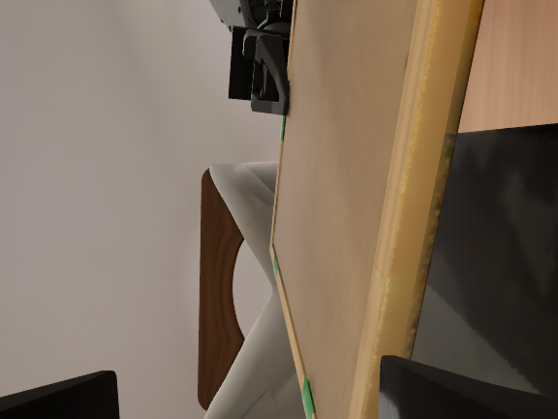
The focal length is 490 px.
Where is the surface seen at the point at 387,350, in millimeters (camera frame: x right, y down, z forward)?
(33, 43, 148)

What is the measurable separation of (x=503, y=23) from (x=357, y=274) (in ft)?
5.477

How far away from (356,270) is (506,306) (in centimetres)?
23.3

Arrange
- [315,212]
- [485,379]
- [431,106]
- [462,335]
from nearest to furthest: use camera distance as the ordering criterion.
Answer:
[431,106] < [315,212] < [485,379] < [462,335]

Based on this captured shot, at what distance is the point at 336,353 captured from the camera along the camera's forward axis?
0.196m

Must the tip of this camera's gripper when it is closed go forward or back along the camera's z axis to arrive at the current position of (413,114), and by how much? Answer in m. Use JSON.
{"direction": "forward", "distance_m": 0.035}

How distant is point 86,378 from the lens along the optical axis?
0.081m

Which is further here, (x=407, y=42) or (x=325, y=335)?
(x=325, y=335)

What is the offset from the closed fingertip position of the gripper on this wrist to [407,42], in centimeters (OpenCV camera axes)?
(4.2, -8.3, 4.6)

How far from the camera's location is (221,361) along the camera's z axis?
812 millimetres

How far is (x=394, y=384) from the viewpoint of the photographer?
7.9 cm

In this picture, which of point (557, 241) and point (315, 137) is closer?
point (315, 137)

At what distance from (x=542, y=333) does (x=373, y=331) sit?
0.230 m

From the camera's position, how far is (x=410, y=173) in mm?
131

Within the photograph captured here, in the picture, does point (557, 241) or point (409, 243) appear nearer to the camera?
point (409, 243)

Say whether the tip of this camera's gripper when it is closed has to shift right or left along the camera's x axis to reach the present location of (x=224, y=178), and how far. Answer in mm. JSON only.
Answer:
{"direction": "left", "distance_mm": 85}

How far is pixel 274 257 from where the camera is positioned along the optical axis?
39.3 centimetres

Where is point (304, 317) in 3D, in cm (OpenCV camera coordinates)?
(1.4, 5.9, 26.6)

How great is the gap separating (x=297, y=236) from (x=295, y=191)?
0.108 ft

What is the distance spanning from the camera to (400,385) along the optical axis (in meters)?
0.075

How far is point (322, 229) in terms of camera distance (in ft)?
0.772

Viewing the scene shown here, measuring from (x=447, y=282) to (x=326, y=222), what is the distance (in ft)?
0.811

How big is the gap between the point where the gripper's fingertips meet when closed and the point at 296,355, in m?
0.186

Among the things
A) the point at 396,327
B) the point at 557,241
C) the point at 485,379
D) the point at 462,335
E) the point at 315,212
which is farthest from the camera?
the point at 462,335

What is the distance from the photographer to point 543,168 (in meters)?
0.323

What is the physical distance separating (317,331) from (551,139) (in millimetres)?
209

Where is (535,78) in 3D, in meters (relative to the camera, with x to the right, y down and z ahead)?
(0.750, -0.384, 1.418)
